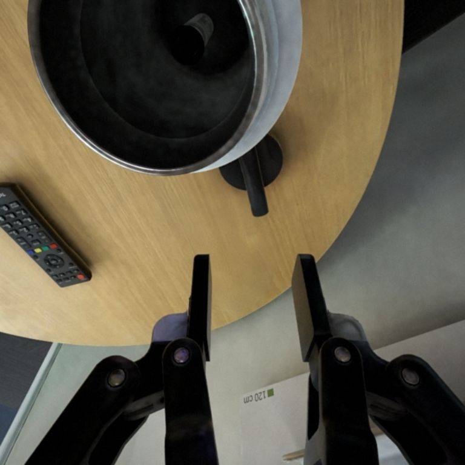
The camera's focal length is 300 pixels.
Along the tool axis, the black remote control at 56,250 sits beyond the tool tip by 17cm.
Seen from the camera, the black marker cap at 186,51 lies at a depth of 16cm.
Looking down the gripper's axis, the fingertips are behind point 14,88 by 22cm.
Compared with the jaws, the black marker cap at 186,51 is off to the left.
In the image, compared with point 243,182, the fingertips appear lower.
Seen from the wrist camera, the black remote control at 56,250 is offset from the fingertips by 23cm to the left.
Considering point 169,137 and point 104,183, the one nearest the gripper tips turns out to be point 169,137.
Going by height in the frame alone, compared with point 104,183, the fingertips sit lower.
